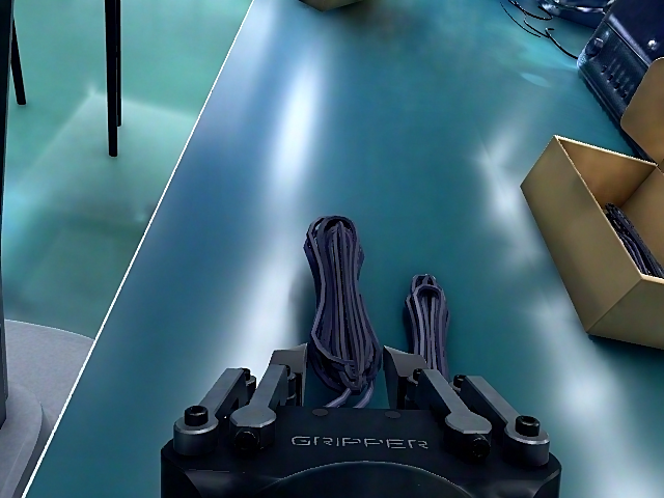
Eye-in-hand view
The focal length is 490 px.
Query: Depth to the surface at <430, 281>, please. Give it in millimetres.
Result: Around 308 millimetres.
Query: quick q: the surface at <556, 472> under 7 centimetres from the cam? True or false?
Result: False
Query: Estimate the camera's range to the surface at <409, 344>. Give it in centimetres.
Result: Looks like 27.7 centimetres.
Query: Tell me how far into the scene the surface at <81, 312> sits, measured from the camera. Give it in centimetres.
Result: Approximately 106.7 centimetres.
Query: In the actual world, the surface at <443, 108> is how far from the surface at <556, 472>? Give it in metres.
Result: It's about 0.467 metres.
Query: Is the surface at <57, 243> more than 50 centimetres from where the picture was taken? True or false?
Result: True
